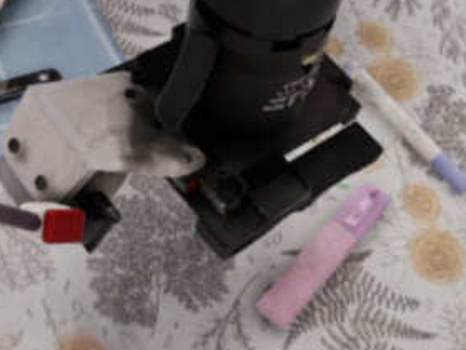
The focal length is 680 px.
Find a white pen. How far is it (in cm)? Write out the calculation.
Location: (416, 134)
Edge pixels: (345, 63), (435, 157)
Span in pixels = √((435 − 345)² + (157 − 63)²) = 130 px
Real span ≈ 9.7 cm
Depth = focal length × real span ÷ span in pixels = 680 × 9.7 ÷ 130 = 50.7 cm
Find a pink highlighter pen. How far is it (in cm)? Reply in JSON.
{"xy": [288, 290], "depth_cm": 40.7}
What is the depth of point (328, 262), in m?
0.419
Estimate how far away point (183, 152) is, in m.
0.278
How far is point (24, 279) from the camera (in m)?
0.404
